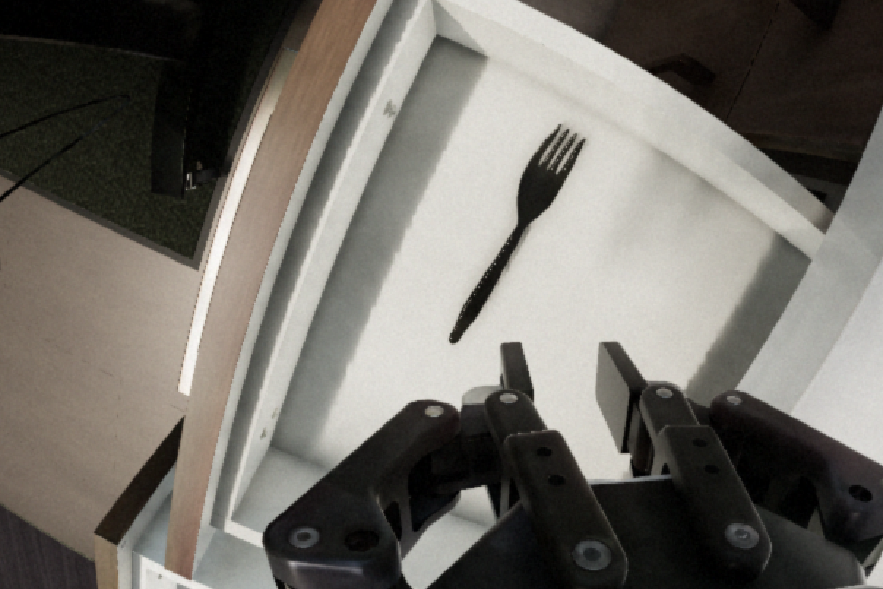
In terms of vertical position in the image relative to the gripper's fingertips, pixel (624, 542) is further down.
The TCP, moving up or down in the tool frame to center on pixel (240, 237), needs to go 0.04 metres up.
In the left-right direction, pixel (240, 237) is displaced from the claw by 0.12 metres to the left.
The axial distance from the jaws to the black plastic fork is 0.14 metres.
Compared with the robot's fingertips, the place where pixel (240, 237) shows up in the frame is higher.
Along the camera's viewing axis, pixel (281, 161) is 0.17 metres out.
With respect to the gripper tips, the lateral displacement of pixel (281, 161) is 0.10 metres to the left.
